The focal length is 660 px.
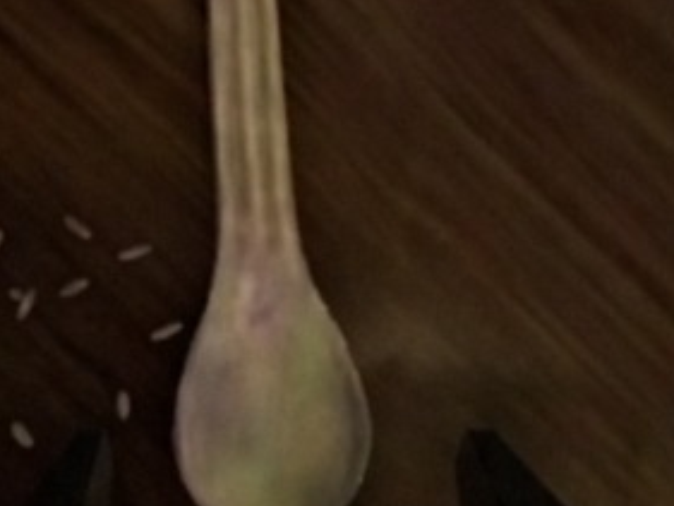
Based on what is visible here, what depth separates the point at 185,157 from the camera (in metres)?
0.123

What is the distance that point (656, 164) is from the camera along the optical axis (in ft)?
0.449

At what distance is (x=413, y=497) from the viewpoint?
0.131 meters

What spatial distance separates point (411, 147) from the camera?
130 millimetres

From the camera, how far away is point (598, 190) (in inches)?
5.32

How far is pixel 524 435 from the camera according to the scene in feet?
0.439

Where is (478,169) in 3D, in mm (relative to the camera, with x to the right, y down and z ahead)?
(25, -15, 132)

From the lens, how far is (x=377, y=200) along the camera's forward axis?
12.9 centimetres

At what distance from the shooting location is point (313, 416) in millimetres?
125

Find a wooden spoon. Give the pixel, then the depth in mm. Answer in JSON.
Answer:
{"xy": [267, 382], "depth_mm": 124}
